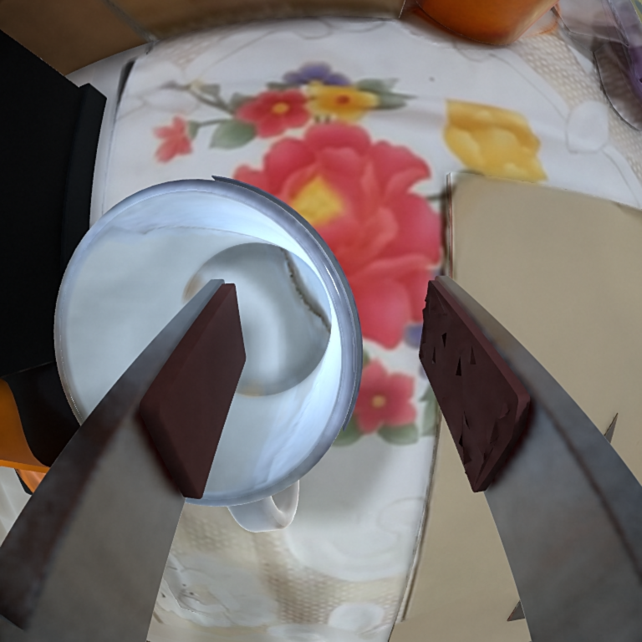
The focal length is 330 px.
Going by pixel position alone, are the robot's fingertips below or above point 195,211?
below
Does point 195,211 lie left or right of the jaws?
left
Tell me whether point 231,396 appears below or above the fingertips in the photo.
below
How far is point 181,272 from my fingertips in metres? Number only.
0.086
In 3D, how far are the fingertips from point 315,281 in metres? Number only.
0.076
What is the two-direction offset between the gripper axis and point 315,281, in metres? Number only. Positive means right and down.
-0.005, 0.017
